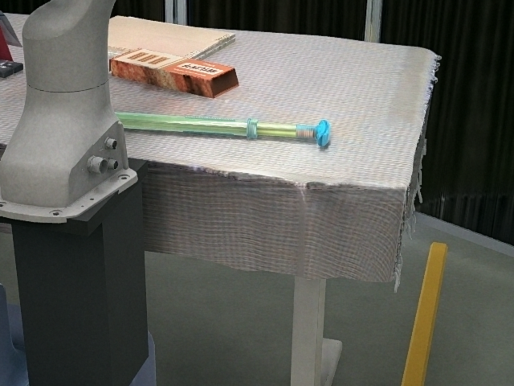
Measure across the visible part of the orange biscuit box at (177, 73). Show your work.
True size ≈ 24.9 cm
Endpoints: (109, 59), (238, 86)
Apparent size = √((238 − 109)² + (86 − 59)²) = 132 px
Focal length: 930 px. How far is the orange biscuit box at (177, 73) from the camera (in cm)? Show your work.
Depth = focal length × true size / apparent size = 930 × 24.9 / 132 = 175.4 cm
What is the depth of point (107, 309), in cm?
132.6
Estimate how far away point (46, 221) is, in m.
1.189
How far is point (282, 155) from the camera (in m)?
1.425
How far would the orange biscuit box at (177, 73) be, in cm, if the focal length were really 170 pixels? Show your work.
Depth = focal length × true size / apparent size = 170 × 24.9 / 132 = 32.1 cm
